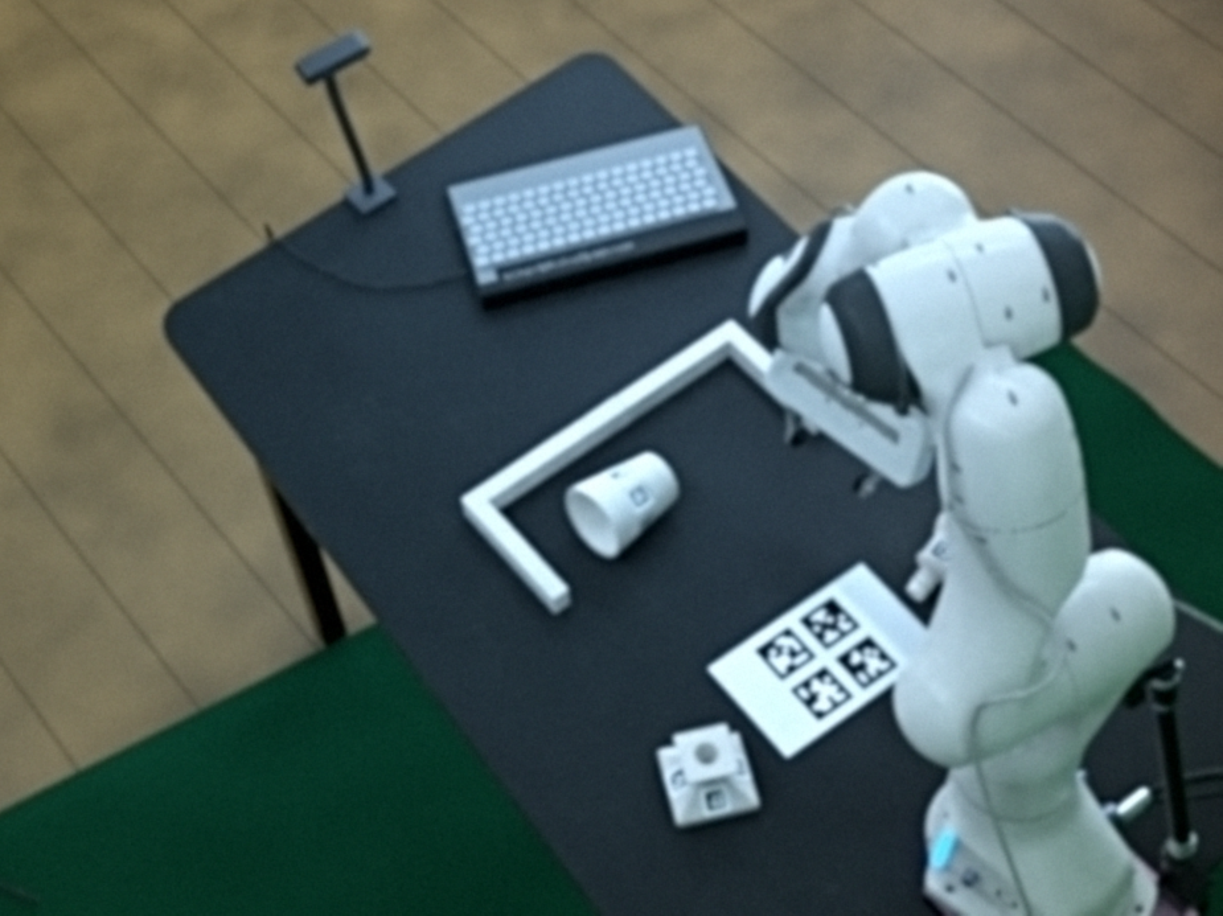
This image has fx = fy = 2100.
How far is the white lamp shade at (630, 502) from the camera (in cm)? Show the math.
Actual size ≈ 12.2 cm
Edges: (577, 529), (675, 480)
Size in pixels = √((675 - 577)² + (529 - 480)²) = 110 px
Distance = focal length × actual size / size in pixels = 2100 × 12.2 / 110 = 232.9 cm
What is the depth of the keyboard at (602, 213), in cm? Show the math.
Actual size ≈ 33.5 cm
Edges: (464, 249), (726, 182)
Size in pixels = √((726 - 464)² + (249 - 182)²) = 270 px
Distance = focal length × actual size / size in pixels = 2100 × 33.5 / 270 = 260.6 cm
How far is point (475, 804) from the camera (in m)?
2.936
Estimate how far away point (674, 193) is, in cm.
258.3
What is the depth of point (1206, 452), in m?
3.198
